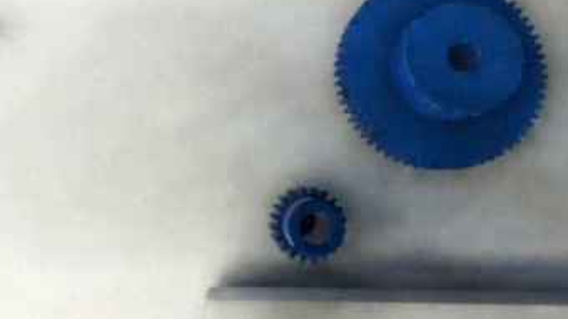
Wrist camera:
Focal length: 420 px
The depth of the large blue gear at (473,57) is one hundred twenty-six millimetres.
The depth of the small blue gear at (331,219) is one hundred fifteen millimetres.
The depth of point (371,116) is one hundred twenty-nine millimetres.
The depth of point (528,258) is one hundred forty-four millimetres.
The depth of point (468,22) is one hundred twenty-three millimetres.
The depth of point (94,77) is one hundred twenty-seven millimetres.
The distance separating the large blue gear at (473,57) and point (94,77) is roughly one hundred fifteen millimetres.
